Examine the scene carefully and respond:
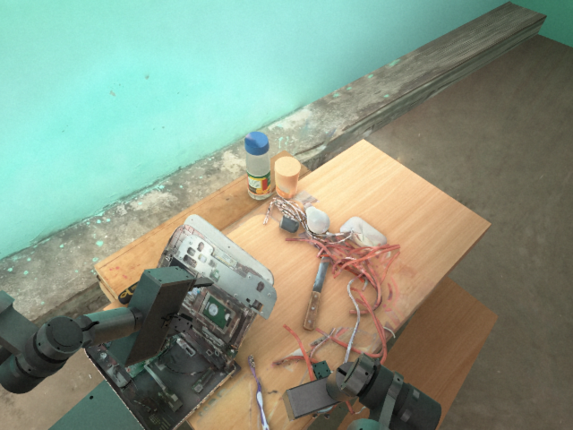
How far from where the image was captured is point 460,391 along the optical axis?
1622 millimetres

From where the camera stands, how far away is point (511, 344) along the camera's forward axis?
1745mm

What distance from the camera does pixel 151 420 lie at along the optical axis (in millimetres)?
833

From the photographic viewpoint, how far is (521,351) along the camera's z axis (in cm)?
172.9

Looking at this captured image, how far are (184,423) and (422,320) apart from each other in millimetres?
891

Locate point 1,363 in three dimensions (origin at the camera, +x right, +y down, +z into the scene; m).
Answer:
(-0.402, 0.209, 0.606)

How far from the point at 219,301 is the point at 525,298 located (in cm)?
156.5

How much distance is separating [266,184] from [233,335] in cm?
77.5

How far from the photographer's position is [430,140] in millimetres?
2470

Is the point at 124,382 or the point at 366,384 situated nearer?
the point at 366,384

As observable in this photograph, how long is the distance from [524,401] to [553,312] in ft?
1.467

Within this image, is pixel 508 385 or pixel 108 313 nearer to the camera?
pixel 108 313

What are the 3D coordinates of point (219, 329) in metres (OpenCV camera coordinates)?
(-0.134, 0.229, 0.863)

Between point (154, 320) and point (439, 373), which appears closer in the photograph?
point (154, 320)

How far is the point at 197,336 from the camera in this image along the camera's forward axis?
0.912 meters

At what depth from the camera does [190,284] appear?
2.477 ft

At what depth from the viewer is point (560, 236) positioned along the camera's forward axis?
6.878ft
